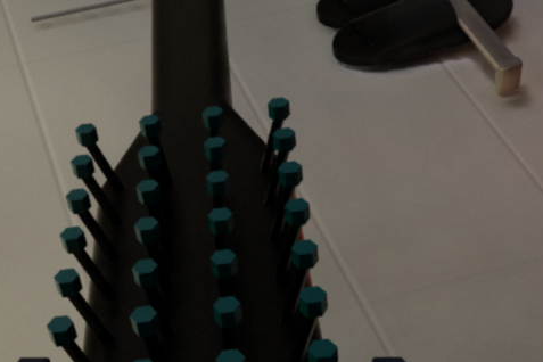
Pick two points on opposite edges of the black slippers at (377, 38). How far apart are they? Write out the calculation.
True span ≈ 18.7 cm
Opposite edges: (333, 53), (456, 12)
Apparent span = √((456 − 333)² + (53 − 12)²) = 130 px
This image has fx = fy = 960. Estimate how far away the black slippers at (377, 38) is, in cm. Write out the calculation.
Distance = focal length × true span / apparent span = 960 × 18.7 / 130 = 138.1 cm
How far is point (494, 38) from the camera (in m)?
1.372
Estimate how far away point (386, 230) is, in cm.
120.8
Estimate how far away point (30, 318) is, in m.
1.136
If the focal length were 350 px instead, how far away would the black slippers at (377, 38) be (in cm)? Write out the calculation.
Distance = focal length × true span / apparent span = 350 × 18.7 / 130 = 50.3 cm
